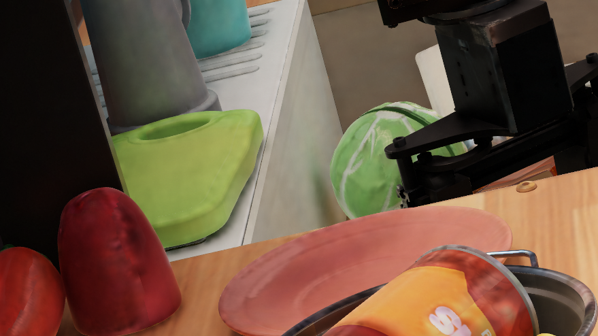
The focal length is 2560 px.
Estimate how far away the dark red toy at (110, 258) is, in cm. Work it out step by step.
True size ~ 5.0 cm
Edges: (87, 190), (135, 332)
Size in the image = sqrt((135 - 87)**2 + (332 - 190)**2) = 150 px
Depth = focal length * true size / size in the image = 2560 * 5.0 / 150 = 85.3 cm
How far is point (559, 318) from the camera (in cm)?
72.0
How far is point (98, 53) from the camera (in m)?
1.03
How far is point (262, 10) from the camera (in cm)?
118.5
